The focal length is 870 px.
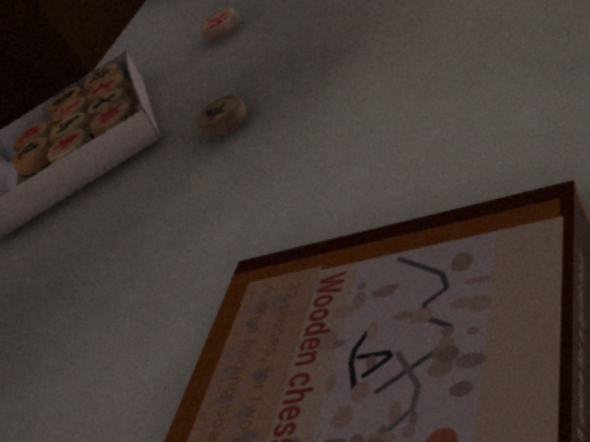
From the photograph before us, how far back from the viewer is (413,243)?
26.3 centimetres

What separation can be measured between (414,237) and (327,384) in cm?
5.8

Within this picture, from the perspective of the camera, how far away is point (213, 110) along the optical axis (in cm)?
45.5

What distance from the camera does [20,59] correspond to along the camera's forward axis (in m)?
1.924

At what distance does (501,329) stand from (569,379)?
2.6cm

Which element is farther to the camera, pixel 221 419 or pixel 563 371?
pixel 221 419

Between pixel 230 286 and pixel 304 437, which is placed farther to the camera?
pixel 230 286

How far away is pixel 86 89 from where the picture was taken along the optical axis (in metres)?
0.553

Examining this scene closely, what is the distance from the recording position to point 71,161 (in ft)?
1.571

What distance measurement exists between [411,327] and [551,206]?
0.053 m

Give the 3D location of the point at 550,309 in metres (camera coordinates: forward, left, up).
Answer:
(0.215, -0.064, -0.022)

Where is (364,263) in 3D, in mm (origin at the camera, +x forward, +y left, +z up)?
(267, -22, -13)

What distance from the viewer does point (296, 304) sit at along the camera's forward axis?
0.269 meters

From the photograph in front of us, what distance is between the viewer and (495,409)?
20.0 centimetres

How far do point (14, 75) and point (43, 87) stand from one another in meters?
0.071

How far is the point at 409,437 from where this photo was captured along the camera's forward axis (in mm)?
206

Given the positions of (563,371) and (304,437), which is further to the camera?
(304,437)

